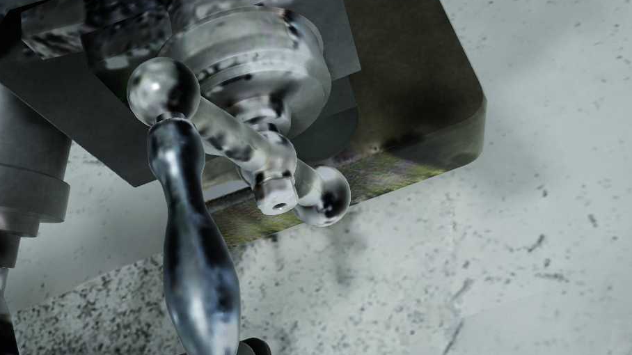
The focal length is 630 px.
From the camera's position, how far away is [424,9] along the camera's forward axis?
113.9 cm

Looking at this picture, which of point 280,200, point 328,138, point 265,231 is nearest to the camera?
point 280,200

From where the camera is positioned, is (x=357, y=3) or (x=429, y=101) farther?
(x=357, y=3)

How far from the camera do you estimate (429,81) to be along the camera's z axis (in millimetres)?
1082

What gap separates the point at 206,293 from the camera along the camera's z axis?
0.656ft

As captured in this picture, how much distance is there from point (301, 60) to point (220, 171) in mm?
805

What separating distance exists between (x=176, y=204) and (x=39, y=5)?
0.562ft

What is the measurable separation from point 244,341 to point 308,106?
80.8cm

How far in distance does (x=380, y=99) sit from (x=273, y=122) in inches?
30.89

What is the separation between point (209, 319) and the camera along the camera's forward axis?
0.649ft

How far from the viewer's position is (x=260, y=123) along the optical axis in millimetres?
318

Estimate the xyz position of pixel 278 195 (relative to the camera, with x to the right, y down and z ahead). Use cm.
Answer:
(-1.8, 0.8, 30.2)

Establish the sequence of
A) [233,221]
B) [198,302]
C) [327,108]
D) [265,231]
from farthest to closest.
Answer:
[265,231], [233,221], [327,108], [198,302]

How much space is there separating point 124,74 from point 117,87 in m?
0.011

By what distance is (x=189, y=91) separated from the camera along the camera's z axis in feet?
0.789

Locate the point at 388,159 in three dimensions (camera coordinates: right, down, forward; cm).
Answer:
(12.2, -3.1, 108.1)

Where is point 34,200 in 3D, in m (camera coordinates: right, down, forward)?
(-0.193, 0.016, 0.432)

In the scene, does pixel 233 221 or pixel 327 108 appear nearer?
pixel 327 108

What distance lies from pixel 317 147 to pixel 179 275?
0.849 metres

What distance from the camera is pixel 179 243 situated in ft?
0.686

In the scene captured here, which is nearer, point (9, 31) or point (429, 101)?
point (9, 31)

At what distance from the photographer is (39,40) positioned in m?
0.322

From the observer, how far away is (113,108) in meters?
0.394
